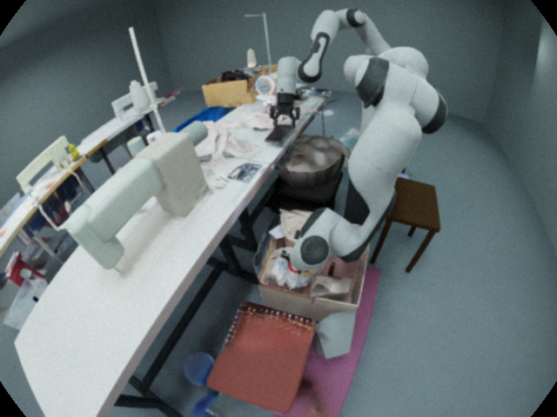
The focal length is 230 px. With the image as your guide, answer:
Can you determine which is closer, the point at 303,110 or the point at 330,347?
the point at 330,347

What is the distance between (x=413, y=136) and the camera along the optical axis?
333mm

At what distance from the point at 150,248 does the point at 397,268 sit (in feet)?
4.483

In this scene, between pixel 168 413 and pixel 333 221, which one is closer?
pixel 333 221

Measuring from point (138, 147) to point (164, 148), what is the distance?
186mm

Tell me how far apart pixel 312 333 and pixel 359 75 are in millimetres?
746

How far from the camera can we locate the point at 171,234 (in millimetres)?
640

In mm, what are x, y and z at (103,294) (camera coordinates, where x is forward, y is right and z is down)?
(492, -518, 253)

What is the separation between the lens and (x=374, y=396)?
2.523ft

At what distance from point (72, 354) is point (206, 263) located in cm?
111.5

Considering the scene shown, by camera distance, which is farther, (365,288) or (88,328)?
(365,288)

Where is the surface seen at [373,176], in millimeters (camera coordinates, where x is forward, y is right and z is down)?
(401, 182, -61)

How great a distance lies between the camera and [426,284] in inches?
45.71

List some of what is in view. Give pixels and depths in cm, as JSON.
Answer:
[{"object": "blue-grey container", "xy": [338, 328], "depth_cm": 69.7}]

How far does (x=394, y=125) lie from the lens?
13.19 inches

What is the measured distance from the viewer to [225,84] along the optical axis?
1.353m

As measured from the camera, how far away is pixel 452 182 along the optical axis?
1.803 meters

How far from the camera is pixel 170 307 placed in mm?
492
